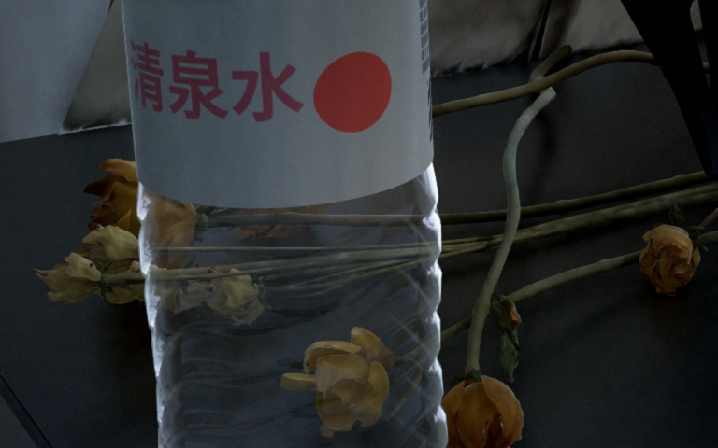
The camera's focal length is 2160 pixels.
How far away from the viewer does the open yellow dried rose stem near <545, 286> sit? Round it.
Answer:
0.62 m
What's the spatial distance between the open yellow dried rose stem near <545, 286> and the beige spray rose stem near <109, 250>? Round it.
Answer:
0.13 m
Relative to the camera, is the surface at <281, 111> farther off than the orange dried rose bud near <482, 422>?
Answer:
nope
